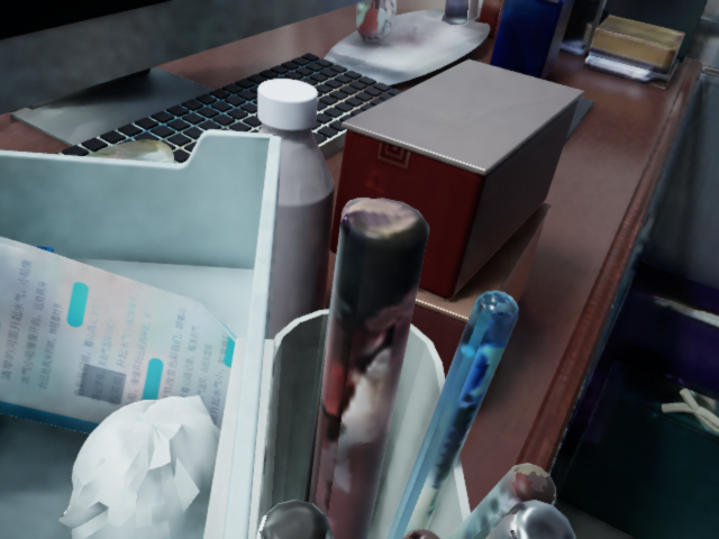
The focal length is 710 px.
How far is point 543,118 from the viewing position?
394 mm

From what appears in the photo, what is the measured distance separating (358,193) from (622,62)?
0.73m

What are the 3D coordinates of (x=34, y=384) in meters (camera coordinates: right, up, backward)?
(-0.090, -0.032, -0.196)

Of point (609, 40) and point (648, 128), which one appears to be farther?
point (609, 40)

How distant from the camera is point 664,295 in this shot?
47.09 inches

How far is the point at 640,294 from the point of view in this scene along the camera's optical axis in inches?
47.05

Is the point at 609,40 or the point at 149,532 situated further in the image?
the point at 609,40

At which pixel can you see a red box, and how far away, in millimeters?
(438, 153), 338 millimeters

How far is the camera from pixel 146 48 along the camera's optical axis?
59.7cm

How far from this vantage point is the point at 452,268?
363mm

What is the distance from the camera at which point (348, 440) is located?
0.485 feet

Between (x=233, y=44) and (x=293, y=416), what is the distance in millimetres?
789

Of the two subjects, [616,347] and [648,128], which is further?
[616,347]

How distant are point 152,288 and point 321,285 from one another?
18.4 cm

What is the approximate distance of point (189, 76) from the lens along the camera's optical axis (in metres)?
0.80

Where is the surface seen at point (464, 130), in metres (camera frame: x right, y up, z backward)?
(0.054, 0.071, -0.366)

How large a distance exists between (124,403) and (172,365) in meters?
0.02

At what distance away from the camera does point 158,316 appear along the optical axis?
230 mm
